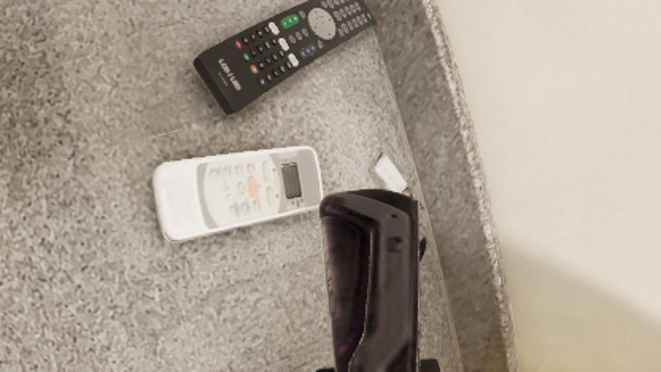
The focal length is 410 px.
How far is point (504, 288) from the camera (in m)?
0.434
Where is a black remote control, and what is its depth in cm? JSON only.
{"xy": [307, 35], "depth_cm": 31.9}
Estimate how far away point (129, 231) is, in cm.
24.5
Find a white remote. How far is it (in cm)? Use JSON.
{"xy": [248, 191], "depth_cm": 28.9}
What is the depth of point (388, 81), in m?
0.418
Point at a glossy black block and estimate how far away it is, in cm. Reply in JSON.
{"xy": [355, 240], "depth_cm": 21.6}
